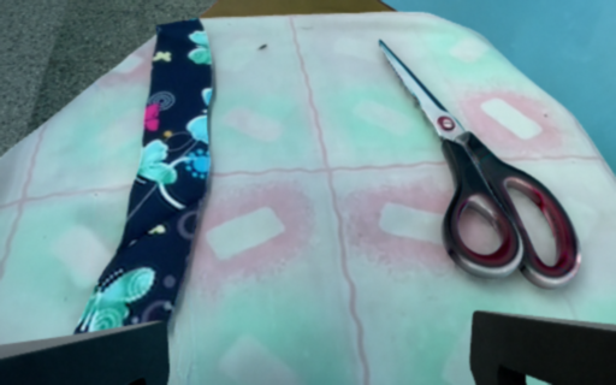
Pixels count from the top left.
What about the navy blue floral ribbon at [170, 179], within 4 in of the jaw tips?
no

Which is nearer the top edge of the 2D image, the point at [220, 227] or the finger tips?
the point at [220, 227]

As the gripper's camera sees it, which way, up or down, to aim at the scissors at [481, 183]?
up

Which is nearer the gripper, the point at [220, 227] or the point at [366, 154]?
the point at [220, 227]

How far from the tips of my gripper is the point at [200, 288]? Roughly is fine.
about 5 in

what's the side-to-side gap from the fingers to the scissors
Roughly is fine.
right 4 in

